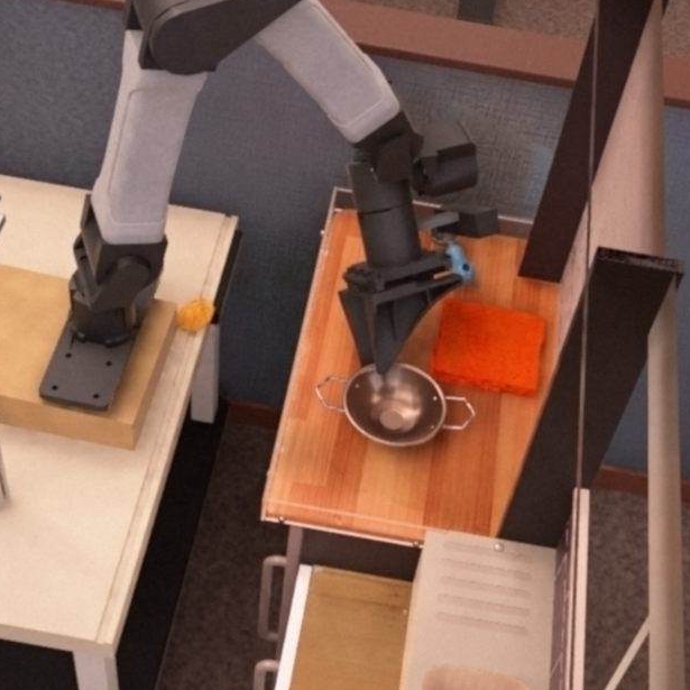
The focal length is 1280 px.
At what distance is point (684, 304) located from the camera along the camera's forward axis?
4.983 ft

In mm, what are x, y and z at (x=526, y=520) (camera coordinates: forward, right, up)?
(1134, 161, -155)

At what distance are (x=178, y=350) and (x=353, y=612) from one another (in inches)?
12.93

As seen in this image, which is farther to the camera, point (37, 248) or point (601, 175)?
point (37, 248)

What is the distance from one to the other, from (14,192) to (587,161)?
64.5cm

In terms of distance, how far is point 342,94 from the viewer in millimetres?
1106

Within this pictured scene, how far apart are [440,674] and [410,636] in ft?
0.195

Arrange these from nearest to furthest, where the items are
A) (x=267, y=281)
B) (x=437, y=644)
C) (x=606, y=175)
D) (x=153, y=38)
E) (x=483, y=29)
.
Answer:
1. (x=153, y=38)
2. (x=437, y=644)
3. (x=606, y=175)
4. (x=483, y=29)
5. (x=267, y=281)

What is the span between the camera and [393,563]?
122.6 centimetres

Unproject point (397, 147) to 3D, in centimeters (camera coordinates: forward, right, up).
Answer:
(116.2, 4.8, 18.0)

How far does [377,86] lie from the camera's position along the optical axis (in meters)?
1.113

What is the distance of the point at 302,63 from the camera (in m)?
1.064

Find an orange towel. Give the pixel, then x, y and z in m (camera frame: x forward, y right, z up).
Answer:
(470, 348), at (1.320, 0.130, -0.003)

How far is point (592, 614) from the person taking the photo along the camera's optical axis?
1.693 metres

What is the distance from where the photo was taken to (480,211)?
1.249 m

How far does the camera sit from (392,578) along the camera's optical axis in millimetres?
1248

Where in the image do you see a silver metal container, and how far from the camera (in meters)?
(398, 406), 1.274 meters

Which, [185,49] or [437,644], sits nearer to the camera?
[185,49]

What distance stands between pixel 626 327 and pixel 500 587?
12.52 inches
